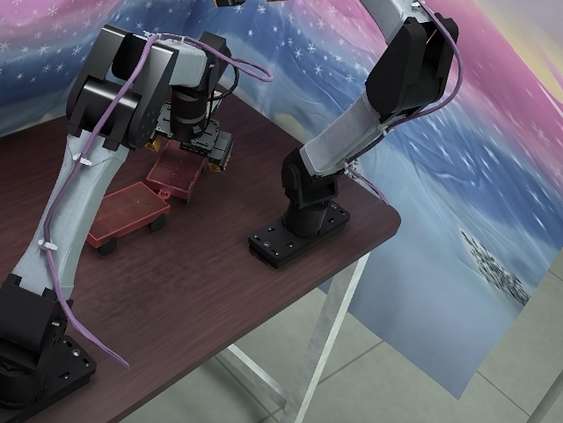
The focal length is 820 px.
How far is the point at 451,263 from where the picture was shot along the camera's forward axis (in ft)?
5.03

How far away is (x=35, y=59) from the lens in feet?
4.20

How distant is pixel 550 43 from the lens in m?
1.26

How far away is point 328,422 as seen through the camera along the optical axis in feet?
6.70

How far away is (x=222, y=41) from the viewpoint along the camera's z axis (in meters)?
1.26

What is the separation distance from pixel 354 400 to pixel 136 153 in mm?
986

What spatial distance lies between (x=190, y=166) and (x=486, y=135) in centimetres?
51.1

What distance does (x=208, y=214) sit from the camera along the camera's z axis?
1.38 m

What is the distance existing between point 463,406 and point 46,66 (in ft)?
4.73

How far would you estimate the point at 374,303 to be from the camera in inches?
65.65

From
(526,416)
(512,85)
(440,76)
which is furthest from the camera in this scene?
(526,416)

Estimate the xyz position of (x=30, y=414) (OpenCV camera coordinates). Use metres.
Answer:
(-0.309, 0.249, 1.003)

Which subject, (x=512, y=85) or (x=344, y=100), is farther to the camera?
(x=344, y=100)

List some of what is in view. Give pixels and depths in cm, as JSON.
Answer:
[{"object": "red carriage", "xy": [133, 201], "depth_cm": 129.6}]

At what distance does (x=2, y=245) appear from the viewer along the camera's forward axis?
121.8 centimetres

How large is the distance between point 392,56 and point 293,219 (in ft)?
1.23

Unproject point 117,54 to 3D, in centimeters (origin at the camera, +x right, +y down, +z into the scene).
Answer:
(-19.8, -19.0, 98.5)

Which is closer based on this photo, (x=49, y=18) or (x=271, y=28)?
(x=49, y=18)
